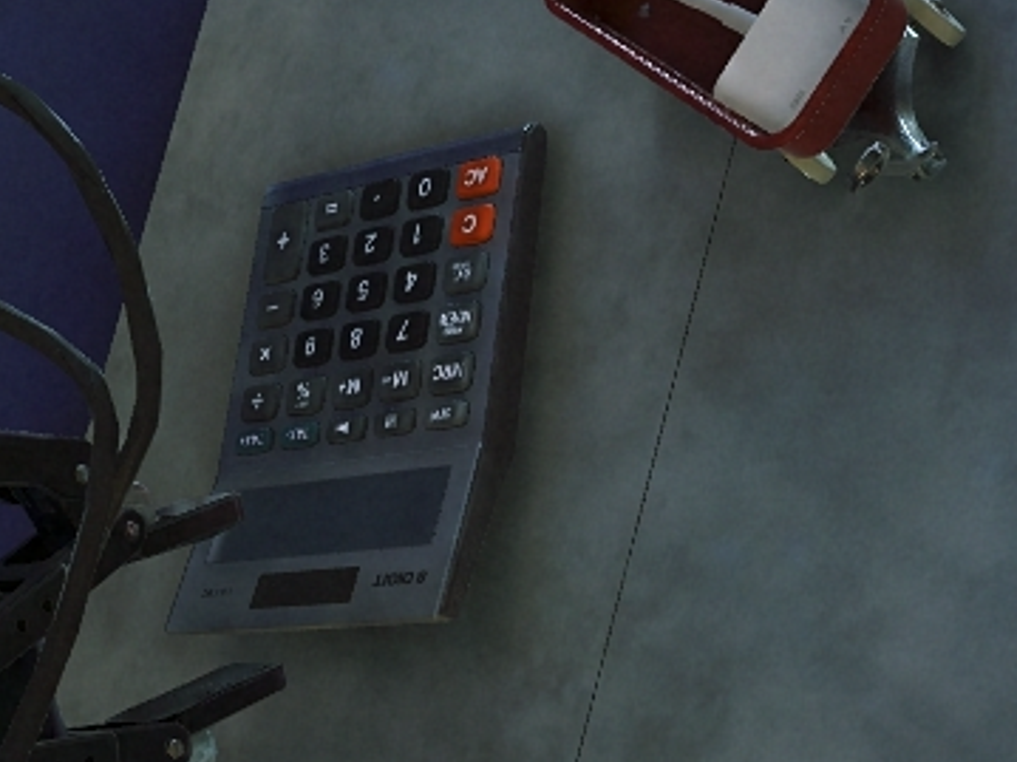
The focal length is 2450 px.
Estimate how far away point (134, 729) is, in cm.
58.0
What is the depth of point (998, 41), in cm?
57.5
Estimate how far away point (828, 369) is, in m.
0.584
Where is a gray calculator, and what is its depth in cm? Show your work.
Location: (369, 361)
Edges: (319, 628), (431, 145)
Apparent size = √((431 - 319)² + (628 - 145)²) = 496 px
Real size ≈ 14.0 cm
Depth = focal length · real size / apparent size = 2450 · 14.0 / 496 = 69.2 cm
